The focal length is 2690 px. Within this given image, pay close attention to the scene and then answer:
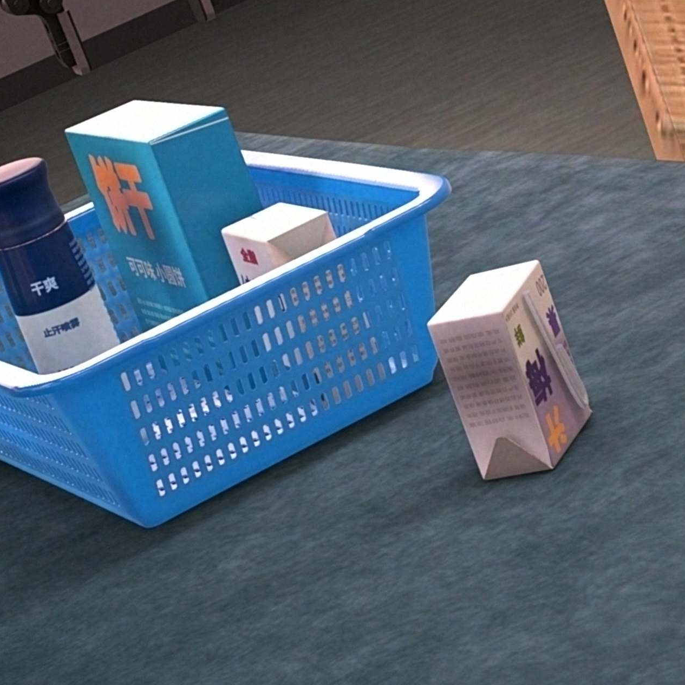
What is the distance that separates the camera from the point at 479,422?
1311 millimetres

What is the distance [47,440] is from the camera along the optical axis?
1.469 metres

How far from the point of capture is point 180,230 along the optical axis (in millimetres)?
1541

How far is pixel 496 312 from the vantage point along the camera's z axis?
1.283 meters

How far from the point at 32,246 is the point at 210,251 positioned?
108 mm

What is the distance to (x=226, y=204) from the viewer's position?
1.549 metres

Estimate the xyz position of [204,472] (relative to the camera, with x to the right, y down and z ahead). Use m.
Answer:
(-0.073, 0.069, 1.429)

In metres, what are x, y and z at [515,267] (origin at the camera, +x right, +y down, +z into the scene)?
(0.086, -0.037, 1.336)

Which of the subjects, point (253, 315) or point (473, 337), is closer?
point (473, 337)

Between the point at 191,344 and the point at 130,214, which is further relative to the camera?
the point at 130,214

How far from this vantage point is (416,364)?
1480 mm

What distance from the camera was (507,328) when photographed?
4.216ft

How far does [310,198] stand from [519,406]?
33.8cm

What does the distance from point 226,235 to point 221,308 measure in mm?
134

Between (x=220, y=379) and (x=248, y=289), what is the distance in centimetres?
5.4

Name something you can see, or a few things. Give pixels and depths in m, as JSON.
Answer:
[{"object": "blue basket", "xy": [47, 418], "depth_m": 1.434}]

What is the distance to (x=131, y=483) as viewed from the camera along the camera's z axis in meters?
1.409

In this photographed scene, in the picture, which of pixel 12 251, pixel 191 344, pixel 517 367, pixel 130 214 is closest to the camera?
pixel 517 367
